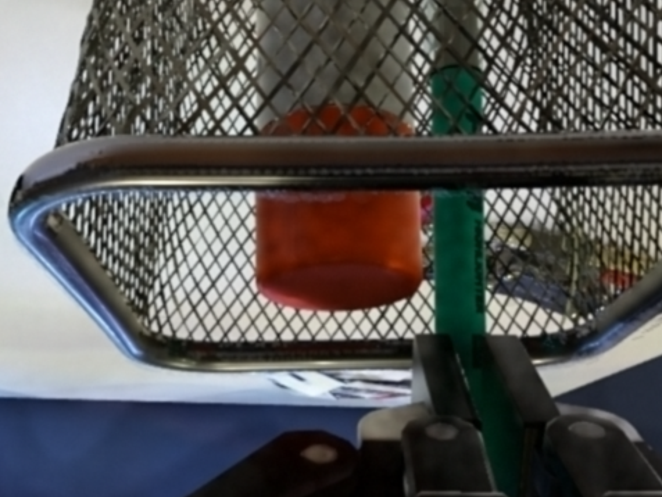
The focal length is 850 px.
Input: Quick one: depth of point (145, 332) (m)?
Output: Somewhere near 0.166 m.
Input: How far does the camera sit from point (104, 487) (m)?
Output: 0.747 m or so.
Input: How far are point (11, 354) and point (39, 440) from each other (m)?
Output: Approximately 0.178 m.
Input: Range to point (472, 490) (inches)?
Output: Its depth is about 4.2 in.
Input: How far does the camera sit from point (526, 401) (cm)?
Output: 13.7 cm from the camera.
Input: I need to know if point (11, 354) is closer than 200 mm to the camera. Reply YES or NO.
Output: NO
